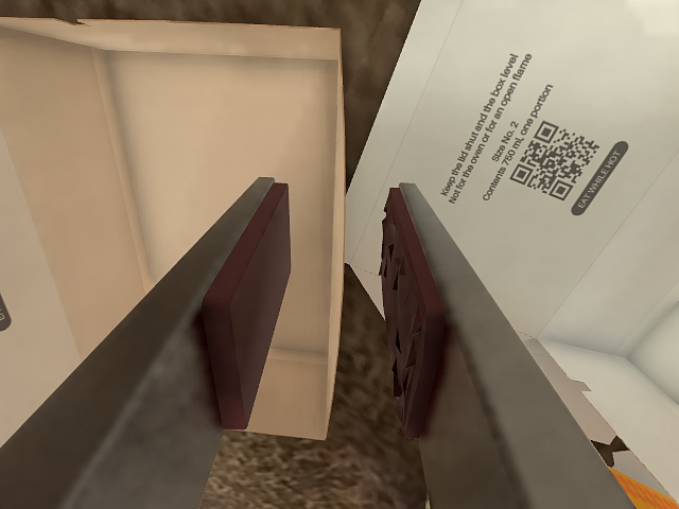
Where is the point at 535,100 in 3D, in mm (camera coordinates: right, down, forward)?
(82, -65, 154)

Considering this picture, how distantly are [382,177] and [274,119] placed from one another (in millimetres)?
56

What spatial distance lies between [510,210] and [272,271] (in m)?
0.146

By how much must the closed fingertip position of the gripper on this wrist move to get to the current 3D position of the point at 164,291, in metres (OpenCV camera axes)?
(-0.018, 0.009, -0.042)

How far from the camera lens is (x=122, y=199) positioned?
18.0 cm

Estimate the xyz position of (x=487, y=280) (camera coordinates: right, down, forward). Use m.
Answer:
(0.076, 0.013, 0.188)

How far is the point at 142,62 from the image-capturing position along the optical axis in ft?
0.527

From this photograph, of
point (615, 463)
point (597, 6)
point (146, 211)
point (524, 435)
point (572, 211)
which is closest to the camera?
point (524, 435)

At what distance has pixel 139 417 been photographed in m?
0.028

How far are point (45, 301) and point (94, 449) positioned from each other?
161 millimetres

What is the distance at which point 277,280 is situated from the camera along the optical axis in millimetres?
68

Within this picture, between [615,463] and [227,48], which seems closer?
[227,48]

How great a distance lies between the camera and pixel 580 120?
0.506 feet

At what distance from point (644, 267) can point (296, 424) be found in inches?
7.32

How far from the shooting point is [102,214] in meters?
0.169

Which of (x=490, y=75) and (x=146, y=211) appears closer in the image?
(x=490, y=75)

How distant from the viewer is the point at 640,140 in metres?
0.154

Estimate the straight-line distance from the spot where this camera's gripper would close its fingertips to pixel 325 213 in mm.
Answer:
102

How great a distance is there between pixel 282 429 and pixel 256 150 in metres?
0.135

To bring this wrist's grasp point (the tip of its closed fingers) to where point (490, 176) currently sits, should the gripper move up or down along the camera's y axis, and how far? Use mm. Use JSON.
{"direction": "up", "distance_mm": 30}

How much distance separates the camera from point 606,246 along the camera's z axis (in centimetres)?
17.3

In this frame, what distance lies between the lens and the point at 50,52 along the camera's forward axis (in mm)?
137

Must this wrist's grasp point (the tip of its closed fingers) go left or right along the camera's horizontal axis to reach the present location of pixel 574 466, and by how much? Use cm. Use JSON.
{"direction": "right", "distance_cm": 1.6}

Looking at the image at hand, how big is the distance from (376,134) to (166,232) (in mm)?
121

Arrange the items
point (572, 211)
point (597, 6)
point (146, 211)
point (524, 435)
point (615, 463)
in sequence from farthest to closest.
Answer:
point (615, 463), point (146, 211), point (572, 211), point (597, 6), point (524, 435)

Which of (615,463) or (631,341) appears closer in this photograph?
(631,341)

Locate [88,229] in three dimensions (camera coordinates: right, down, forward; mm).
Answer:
(-111, -11, 163)
